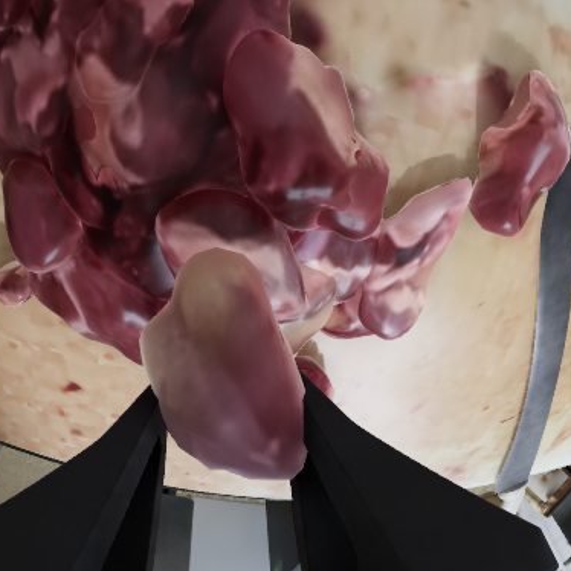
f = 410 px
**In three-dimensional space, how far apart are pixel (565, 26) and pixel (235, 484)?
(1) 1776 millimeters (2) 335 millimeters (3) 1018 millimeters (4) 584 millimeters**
(2) 335 millimeters

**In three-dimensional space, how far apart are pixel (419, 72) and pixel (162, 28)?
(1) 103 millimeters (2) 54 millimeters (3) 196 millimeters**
(1) 103 millimeters

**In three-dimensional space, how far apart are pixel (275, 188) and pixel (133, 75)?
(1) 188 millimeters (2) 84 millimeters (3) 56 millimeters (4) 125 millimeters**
(3) 56 millimeters

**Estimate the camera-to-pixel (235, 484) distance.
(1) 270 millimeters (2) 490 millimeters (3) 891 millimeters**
(1) 270 millimeters

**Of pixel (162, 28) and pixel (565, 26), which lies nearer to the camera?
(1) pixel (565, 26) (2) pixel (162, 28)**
(2) pixel (162, 28)

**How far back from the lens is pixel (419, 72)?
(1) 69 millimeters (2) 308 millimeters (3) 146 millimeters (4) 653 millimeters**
(3) 146 millimeters

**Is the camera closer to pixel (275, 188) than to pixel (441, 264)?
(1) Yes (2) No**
(1) Yes

